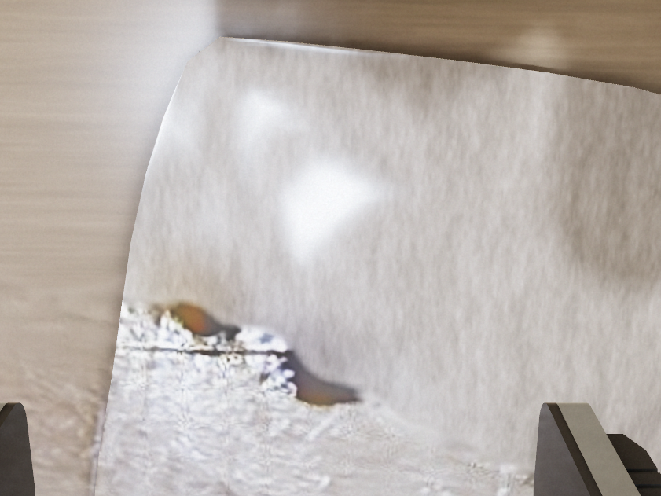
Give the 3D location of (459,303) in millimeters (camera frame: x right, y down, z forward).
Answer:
(63, 27, 467)

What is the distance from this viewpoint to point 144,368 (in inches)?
18.93

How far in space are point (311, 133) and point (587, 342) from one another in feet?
0.56

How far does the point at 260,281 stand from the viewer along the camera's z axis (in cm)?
46.3

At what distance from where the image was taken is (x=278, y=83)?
440 mm

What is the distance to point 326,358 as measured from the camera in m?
0.47

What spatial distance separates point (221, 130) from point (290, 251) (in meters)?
0.07

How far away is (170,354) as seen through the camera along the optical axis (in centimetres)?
47.7

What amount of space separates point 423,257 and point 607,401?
0.404 feet

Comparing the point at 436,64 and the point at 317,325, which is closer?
the point at 436,64

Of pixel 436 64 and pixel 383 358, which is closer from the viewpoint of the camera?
pixel 436 64

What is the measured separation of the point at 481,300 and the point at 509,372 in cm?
4.0

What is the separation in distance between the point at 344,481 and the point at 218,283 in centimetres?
12.7

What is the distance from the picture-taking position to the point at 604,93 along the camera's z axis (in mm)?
445

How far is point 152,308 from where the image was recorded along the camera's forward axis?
47.1 centimetres

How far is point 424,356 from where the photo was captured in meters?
0.47

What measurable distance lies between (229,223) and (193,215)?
0.67 inches

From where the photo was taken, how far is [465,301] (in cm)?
46.7

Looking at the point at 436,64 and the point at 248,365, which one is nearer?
the point at 436,64

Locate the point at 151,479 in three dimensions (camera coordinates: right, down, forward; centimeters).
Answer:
(-9.5, 12.2, 50.3)

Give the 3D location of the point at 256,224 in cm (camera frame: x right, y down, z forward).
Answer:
(-3.5, -1.1, 45.6)
